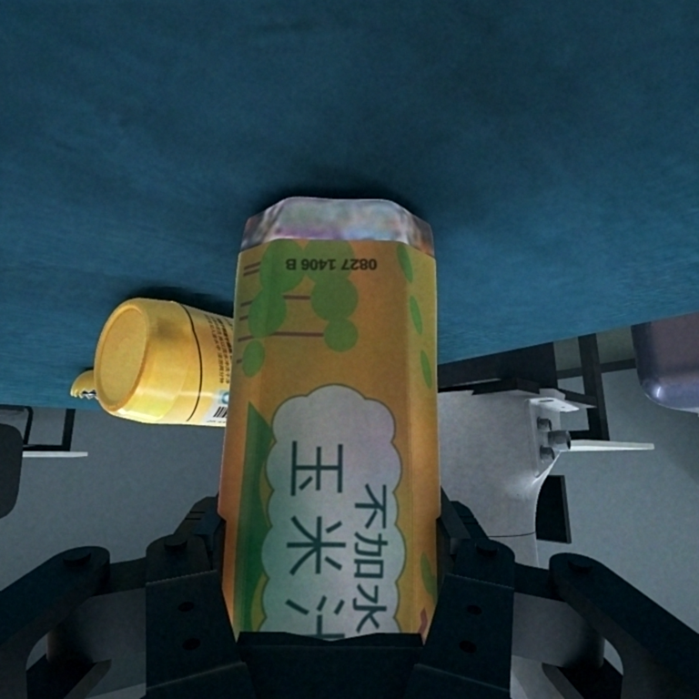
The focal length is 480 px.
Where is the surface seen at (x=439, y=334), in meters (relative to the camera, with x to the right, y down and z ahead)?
(0.054, -0.009, 0.287)

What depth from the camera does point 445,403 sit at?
1.598 ft

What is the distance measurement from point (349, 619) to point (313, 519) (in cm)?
2.3

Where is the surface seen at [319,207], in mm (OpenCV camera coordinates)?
(-8, -39, 131)

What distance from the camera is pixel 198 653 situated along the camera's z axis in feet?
0.218

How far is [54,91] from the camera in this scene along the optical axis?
0.099m

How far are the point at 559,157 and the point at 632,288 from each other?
11.8cm

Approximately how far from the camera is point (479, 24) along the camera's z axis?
0.276 feet

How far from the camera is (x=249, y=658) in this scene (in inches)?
2.90

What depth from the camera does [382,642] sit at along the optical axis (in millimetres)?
79

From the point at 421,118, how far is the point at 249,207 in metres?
0.060

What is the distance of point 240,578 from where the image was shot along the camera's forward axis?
0.364 ft

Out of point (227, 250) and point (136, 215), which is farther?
point (227, 250)

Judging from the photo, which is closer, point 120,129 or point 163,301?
point 120,129

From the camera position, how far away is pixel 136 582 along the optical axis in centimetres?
9.9

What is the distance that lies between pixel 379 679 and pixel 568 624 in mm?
49

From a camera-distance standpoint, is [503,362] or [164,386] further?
[503,362]
